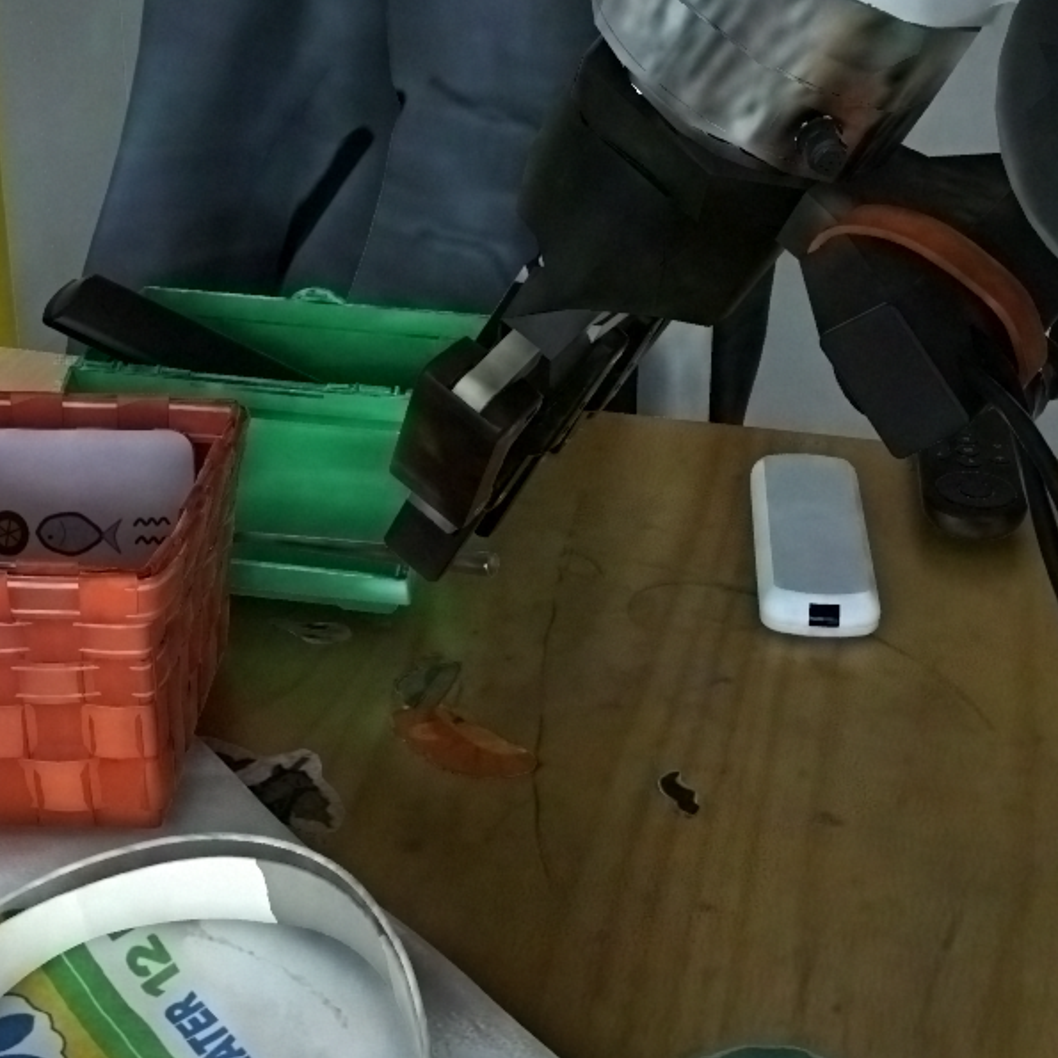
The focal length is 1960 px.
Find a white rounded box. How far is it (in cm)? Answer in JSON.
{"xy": [792, 545], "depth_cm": 67.7}
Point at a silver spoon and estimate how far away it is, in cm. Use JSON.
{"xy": [354, 550], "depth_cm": 62.6}
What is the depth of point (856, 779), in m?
0.578
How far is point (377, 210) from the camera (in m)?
0.927
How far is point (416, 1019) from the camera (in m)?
0.442
